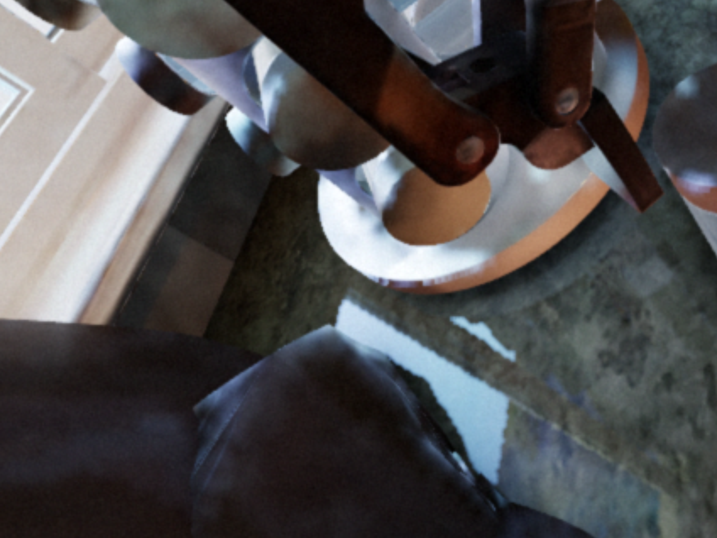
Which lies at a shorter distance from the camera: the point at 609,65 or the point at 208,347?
The point at 609,65, I think.
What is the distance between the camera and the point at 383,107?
About 96 mm.
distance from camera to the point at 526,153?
It's roughly 116 mm from the lens.
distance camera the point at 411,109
The camera is 97 mm from the point at 411,109.
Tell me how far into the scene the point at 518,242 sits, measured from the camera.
The depth is 266 mm.
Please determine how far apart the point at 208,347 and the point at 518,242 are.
Around 166 mm, point to point.
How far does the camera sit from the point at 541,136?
Roughly 114 mm from the viewpoint.
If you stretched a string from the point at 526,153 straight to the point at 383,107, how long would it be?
I get 34 mm.
